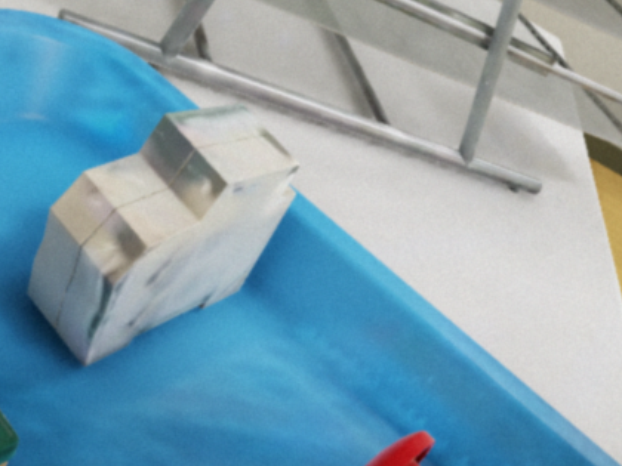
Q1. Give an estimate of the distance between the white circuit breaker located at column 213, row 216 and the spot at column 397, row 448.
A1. Roughly 7.9 centimeters.

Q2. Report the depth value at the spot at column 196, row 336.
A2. Roughly 26.1 centimeters.

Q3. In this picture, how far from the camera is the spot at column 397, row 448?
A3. Roughly 19.5 centimeters.

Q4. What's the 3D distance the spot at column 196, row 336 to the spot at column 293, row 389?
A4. Roughly 3.3 centimeters.

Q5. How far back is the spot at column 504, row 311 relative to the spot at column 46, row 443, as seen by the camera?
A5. Roughly 15.2 centimeters.

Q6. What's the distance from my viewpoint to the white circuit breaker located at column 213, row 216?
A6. Roughly 23.2 centimeters.

